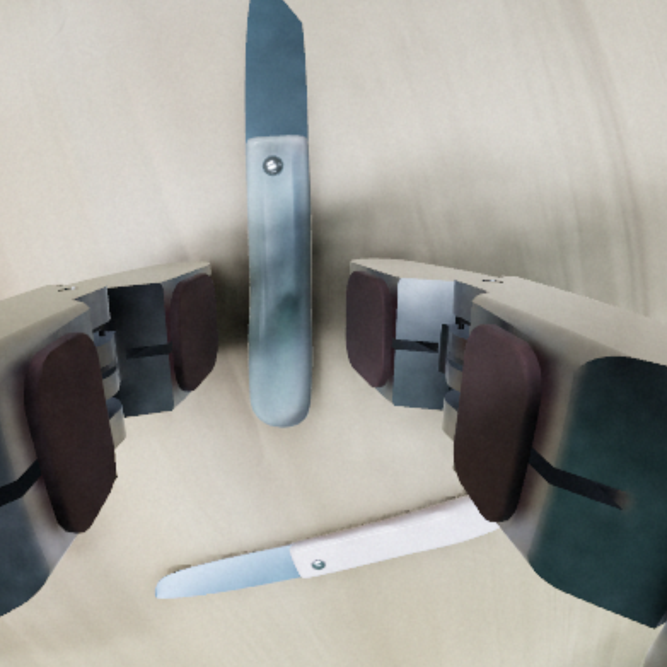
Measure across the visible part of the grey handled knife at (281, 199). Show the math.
Physical size ≈ 2.0 cm
Endpoints: (247, 199), (310, 199)
Size in pixels = 310 − 247 = 63 px
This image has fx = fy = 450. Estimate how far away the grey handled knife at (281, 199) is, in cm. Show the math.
Depth = focal length × physical size / size in pixels = 450 × 2.0 / 63 = 14.3 cm
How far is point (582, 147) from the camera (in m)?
0.15
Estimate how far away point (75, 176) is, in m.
0.14
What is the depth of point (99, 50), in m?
0.13
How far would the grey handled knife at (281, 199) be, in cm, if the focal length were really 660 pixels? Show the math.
Depth = focal length × physical size / size in pixels = 660 × 2.0 / 63 = 21.0 cm
